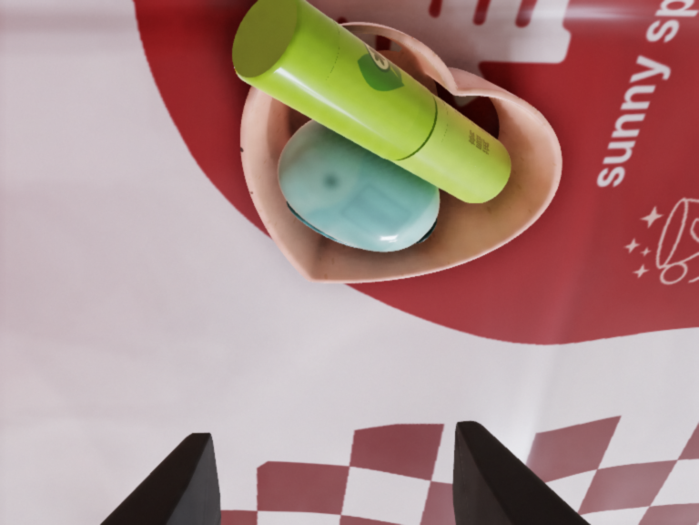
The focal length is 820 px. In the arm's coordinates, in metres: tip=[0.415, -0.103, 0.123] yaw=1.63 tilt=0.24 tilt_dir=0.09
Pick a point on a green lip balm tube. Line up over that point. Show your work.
Green lip balm tube: pixel (461, 175)
Spot straight below the gripper: (320, 83)
Error right in the image ≈ 0.029 m
Error up in the image ≈ -0.011 m
Image right, in the arm's axes = (cos(yaw), sin(yaw)) = (cos(1.63), sin(1.63)) = (-0.059, 0.998)
Image up, in the arm's axes = (-sin(yaw), cos(yaw)) = (-0.998, -0.059)
Move = error right × image right + error up × image up = 0.029 × (-0.059, 0.998) + (-0.011) × (-0.998, -0.059) = (0.009, 0.030) m
Goal = tip + move = (0.415, -0.103) + (0.009, 0.030) = (0.424, -0.073) m
Length of the move = √(0.009² + 0.030²) = 0.031 m
Lined up before the move (within 0.02 m)? 0.031 ≥ 0.02, so no
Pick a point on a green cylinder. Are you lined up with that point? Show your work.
Green cylinder: pixel (288, 41)
Spot straight below the gripper: (320, 83)
Error right in the image ≈ -0.005 m
Error up in the image ≈ 0.031 m
Image right, in the arm's axes = (cos(yaw), sin(yaw)) = (cos(1.63), sin(1.63)) = (-0.059, 0.998)
Image up, in the arm's axes = (-sin(yaw), cos(yaw)) = (-0.998, -0.059)
Move = error right × image right + error up × image up = -0.005 × (-0.059, 0.998) + 0.031 × (-0.998, -0.059) = (-0.031, -0.007) m
Goal = tip + move = (0.415, -0.103) + (-0.031, -0.007) = (0.384, -0.110) m
Length of the move = √((-0.031)² + (-0.007)²) = 0.032 m
Lined up (within 0.02 m)? 0.032 ≥ 0.02, so no
